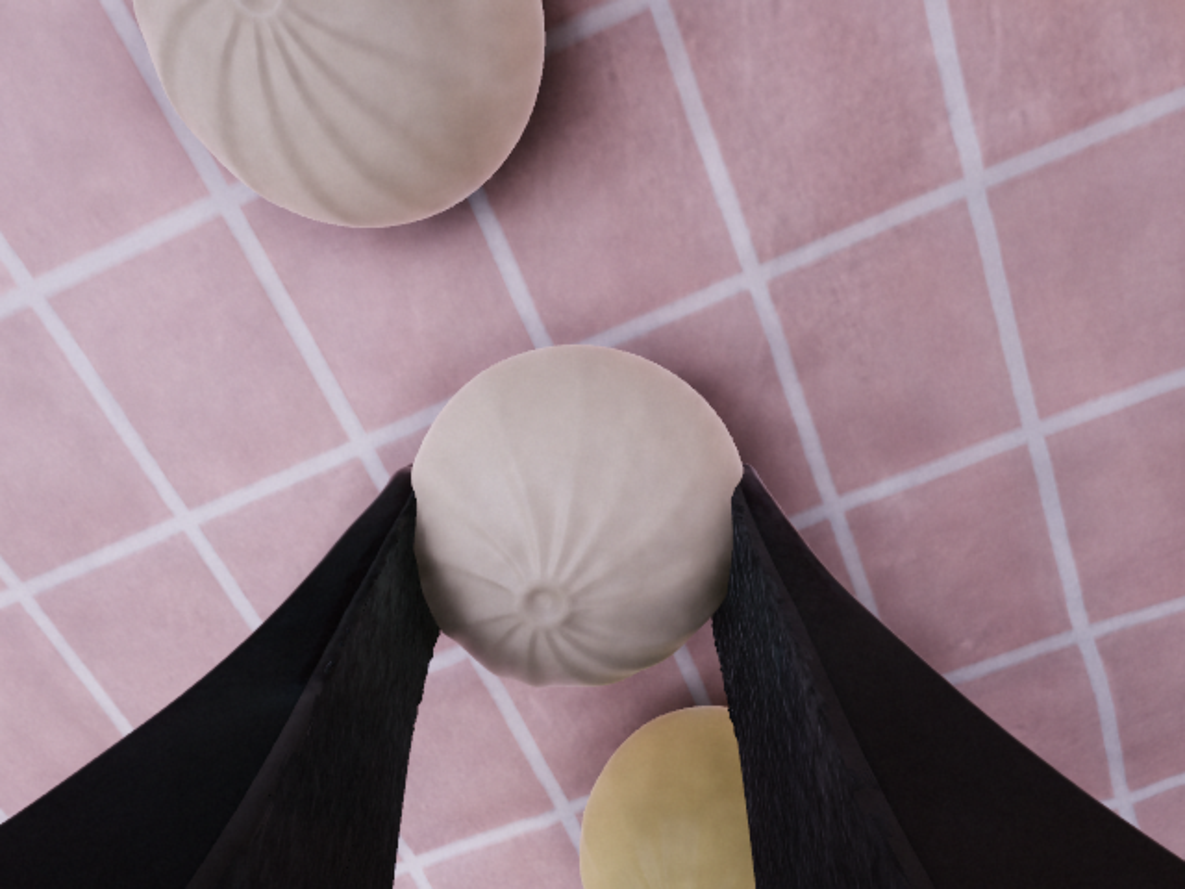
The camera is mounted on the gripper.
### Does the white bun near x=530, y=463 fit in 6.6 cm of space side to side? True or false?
true

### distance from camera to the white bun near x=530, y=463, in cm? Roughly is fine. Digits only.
8

